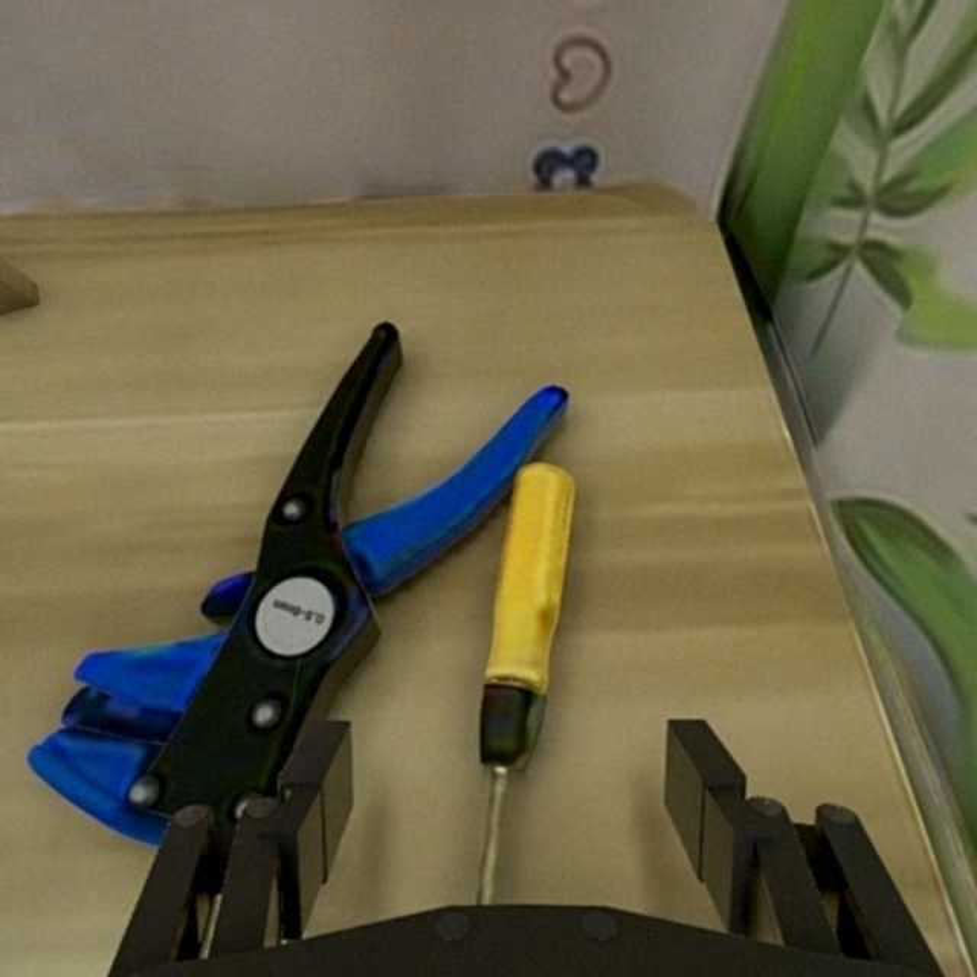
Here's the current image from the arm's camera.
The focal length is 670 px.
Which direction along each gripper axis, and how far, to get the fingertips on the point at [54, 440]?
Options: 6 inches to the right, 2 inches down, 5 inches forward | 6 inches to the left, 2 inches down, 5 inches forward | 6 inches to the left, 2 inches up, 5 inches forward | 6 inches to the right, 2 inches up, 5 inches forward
6 inches to the left, 2 inches up, 5 inches forward
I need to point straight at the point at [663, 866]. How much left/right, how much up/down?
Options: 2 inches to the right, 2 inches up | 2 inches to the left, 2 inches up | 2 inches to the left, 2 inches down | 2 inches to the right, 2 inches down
2 inches to the right, 2 inches down
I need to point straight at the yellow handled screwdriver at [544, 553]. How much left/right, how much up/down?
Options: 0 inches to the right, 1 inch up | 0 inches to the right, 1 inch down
0 inches to the right, 1 inch up
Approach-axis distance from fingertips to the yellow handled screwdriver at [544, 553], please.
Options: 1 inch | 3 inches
3 inches
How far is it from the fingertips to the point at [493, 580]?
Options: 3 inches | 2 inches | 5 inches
3 inches
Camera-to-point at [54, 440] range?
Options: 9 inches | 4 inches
9 inches
